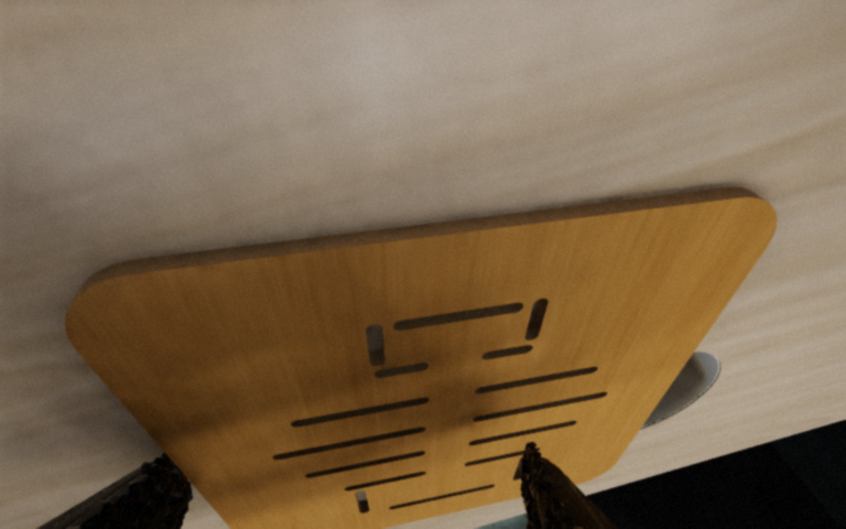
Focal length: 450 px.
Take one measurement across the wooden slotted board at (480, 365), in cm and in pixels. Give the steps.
True size ≈ 14.0 cm
Edge pixels: (128, 409), (702, 339)
Size in the image = √((702 − 128)² + (409 − 339)²) = 578 px
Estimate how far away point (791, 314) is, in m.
0.13
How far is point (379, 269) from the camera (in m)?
0.08
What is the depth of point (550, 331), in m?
0.10
